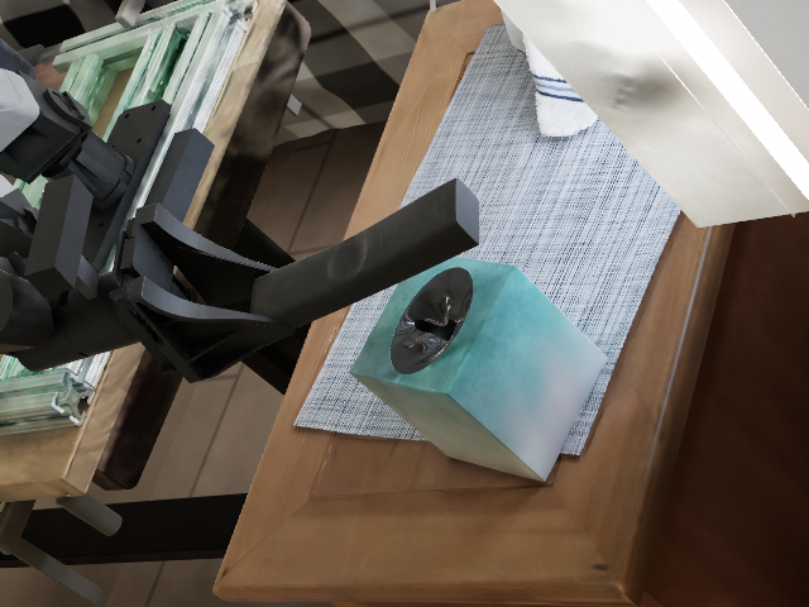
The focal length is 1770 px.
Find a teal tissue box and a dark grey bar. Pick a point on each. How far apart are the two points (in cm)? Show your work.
Teal tissue box: at (477, 367), depth: about 125.7 cm
Dark grey bar: at (352, 276), depth: about 124.9 cm
Offset in the image plane: about 11.0 cm
Depth offset = 125.7 - 124.9 = 0.8 cm
Straight-line distance = sqrt(offset in the image plane^2 + depth offset^2) = sqrt(11.0^2 + 0.8^2) = 11.0 cm
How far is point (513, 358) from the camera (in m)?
1.281
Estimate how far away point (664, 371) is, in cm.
130.6
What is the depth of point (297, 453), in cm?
152.4
